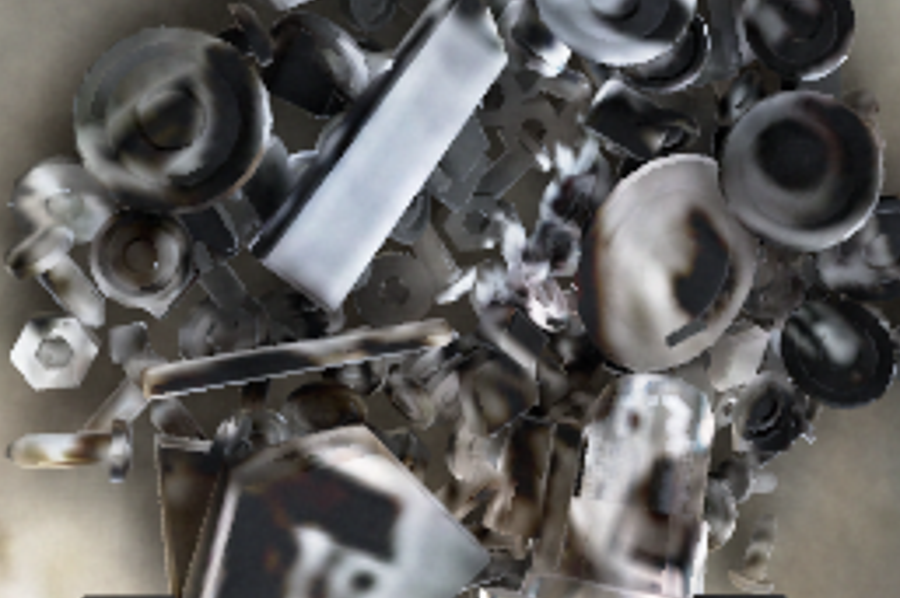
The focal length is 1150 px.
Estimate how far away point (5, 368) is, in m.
0.12
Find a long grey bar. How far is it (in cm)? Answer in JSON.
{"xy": [464, 61], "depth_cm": 13.3}
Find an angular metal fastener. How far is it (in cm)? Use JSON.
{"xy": [351, 578], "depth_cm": 13.8}
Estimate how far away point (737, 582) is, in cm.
19.0
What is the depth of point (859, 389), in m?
0.17
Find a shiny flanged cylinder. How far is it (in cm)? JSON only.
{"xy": [663, 431], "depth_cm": 14.9}
